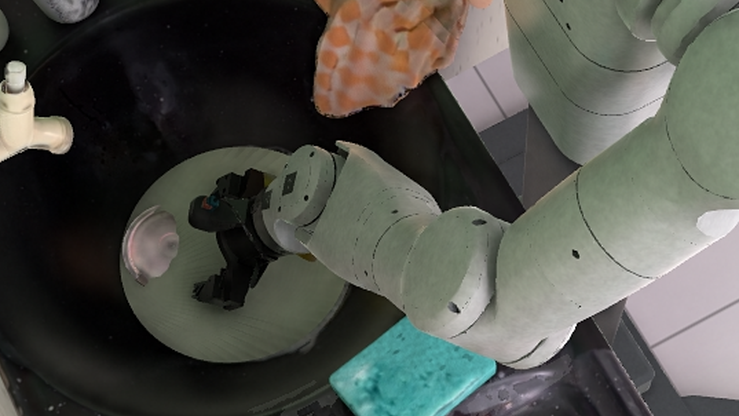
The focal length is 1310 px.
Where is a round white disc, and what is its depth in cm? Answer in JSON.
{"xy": [143, 241], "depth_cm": 144.3}
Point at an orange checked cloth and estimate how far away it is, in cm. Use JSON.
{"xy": [408, 21], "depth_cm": 131.4}
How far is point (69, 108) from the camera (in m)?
1.400
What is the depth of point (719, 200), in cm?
79.0
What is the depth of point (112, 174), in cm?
145.1
